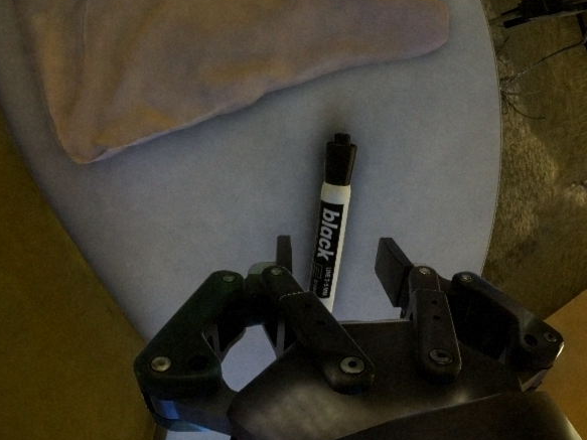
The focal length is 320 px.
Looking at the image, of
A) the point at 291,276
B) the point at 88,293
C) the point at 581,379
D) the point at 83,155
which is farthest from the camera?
the point at 581,379

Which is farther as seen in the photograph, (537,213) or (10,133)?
(537,213)

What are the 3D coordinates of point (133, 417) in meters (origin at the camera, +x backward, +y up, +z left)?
(-0.165, -0.134, 0.106)

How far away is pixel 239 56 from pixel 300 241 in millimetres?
119

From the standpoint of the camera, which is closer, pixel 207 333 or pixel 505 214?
pixel 207 333

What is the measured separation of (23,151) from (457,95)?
30.9 centimetres

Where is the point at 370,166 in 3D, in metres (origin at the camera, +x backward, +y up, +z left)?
(-0.192, 0.033, -0.048)

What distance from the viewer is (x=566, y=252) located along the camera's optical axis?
1.12m

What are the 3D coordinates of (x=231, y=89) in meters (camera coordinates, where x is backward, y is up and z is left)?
(-0.154, 0.069, 0.033)

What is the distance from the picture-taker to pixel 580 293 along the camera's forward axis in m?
1.23

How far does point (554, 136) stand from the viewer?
0.93 m

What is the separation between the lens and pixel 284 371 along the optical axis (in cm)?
7.6

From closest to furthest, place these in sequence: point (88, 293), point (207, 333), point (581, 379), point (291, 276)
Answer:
point (207, 333), point (291, 276), point (88, 293), point (581, 379)

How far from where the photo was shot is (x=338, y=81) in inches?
6.80

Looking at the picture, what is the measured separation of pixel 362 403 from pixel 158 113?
0.16 metres

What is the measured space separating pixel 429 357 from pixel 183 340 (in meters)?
0.07

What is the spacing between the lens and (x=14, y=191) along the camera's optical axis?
0.15 m

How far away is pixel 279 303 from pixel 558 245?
1.59 m

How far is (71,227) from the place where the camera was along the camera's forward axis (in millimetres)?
190

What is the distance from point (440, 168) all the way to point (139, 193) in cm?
20.0

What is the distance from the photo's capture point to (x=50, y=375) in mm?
122

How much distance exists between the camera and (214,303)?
99 mm

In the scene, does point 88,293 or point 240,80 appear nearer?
point 240,80
